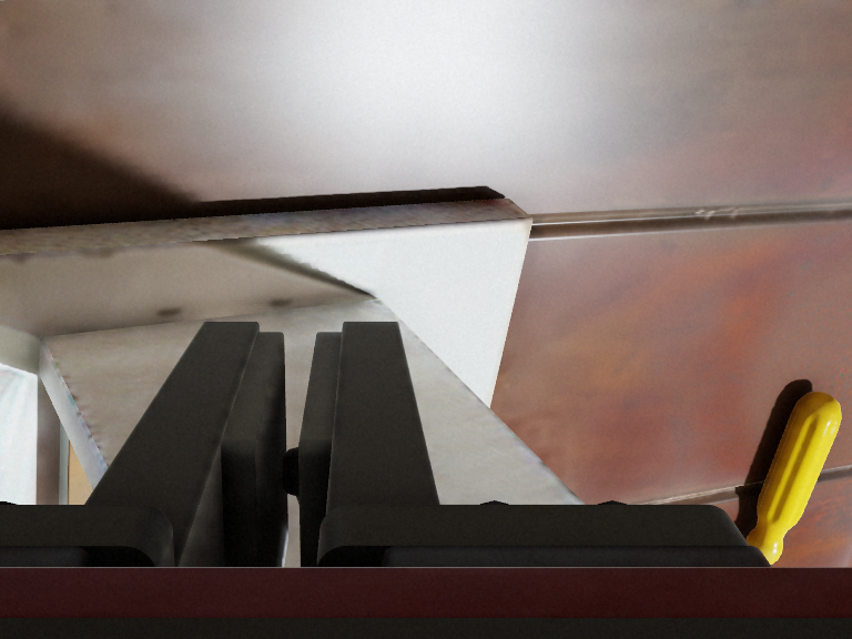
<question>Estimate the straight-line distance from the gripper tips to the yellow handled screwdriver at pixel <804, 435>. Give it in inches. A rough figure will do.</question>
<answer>15 in.</answer>
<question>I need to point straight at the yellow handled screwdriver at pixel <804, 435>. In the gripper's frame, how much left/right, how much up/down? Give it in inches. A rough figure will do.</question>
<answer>7 in to the right and 5 in down.</answer>
